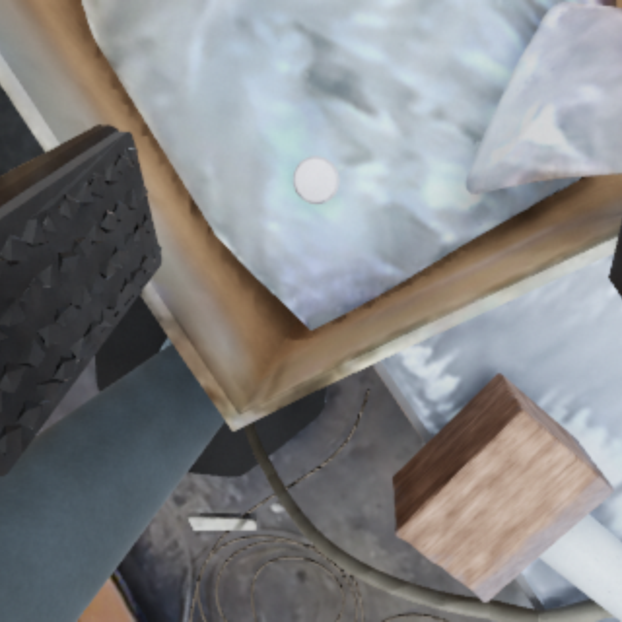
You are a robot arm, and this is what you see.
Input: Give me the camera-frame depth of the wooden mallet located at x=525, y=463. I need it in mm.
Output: 242 millimetres
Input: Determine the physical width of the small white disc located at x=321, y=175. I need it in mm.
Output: 16 millimetres
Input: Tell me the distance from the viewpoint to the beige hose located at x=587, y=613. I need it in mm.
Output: 298 millimetres
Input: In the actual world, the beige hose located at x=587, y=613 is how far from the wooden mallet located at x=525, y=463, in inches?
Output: 5.1 inches
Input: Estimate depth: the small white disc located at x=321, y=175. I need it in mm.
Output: 182 millimetres
